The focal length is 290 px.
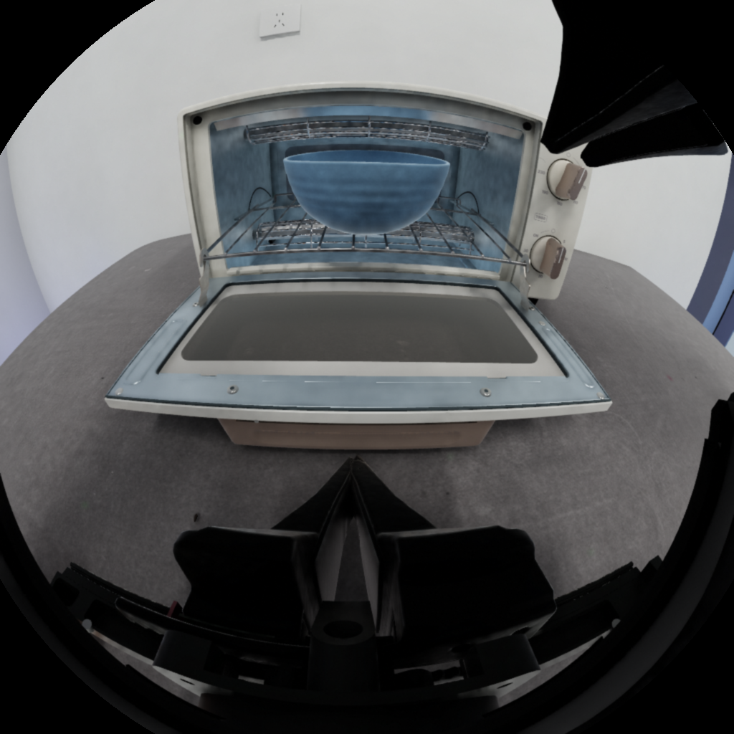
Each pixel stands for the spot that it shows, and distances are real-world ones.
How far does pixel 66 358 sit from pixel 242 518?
1.009 ft

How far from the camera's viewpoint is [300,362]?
149 millimetres

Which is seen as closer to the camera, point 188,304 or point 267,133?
point 188,304

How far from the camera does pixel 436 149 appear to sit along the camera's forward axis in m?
0.321

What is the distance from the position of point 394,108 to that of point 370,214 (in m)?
0.109

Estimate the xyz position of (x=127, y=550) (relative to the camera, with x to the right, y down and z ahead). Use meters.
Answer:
(-0.124, 0.095, 0.093)

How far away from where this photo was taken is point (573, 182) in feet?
0.526

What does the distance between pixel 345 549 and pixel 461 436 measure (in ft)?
0.256

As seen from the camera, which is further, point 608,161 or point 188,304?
point 188,304

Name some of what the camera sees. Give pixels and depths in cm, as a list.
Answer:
- oven wire rack (336, 249): 18.3 cm
- blue bowl (332, 180): 14.2 cm

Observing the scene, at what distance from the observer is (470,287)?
23.4cm

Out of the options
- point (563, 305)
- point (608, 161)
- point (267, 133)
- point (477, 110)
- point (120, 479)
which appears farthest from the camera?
point (563, 305)

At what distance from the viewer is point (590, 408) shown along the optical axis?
0.126 metres

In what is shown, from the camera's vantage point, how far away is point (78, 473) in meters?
0.118

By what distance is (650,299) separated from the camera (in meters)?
0.398

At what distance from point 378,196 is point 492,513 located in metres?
0.184

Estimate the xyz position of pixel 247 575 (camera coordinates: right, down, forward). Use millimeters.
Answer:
(-22, 39, 42)

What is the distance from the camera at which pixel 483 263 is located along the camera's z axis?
292 mm
